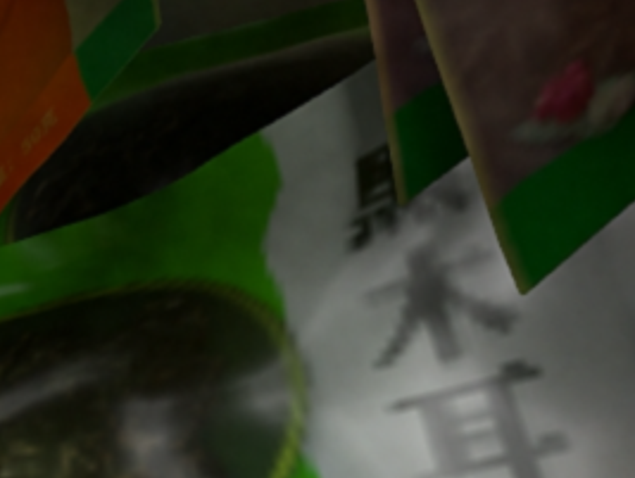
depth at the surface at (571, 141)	20.0 centimeters
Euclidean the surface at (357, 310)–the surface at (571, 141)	13.6 centimeters
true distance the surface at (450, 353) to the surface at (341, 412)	2.4 centimeters
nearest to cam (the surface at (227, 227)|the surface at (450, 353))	the surface at (450, 353)
